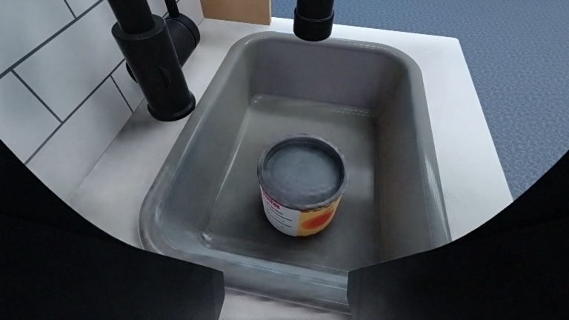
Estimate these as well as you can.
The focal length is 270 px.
From the lens, the tin can located at column 318, row 220 is about 8 inches away.
Out of the point at column 353, row 128 and the tap lever located at column 179, row 18, closest to the camera is the tap lever located at column 179, row 18.
Measured in 3D, the distance from the point at column 238, row 270 to the tap lever located at column 179, row 18 is 7 inches.
From the point at column 201, row 239 to the point at column 353, row 128 it is 7 inches.
Relative to the camera, the point at column 386, row 255 sits at a depth of 8 inches.
The distance between the lens and the point at column 201, row 239 is 8 inches.
